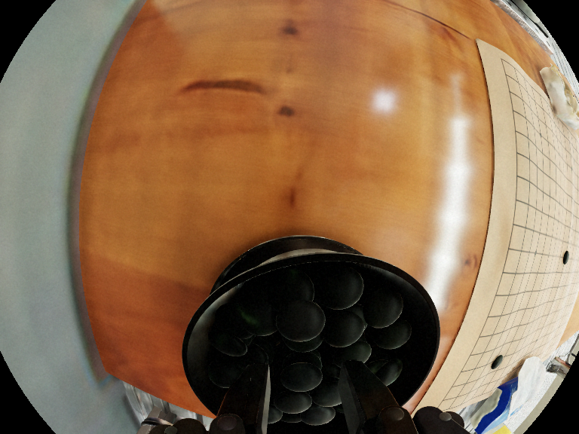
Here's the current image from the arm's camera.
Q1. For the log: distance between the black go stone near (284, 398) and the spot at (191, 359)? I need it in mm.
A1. 52

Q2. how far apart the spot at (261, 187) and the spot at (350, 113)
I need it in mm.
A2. 76

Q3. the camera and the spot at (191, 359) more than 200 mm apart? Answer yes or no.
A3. no

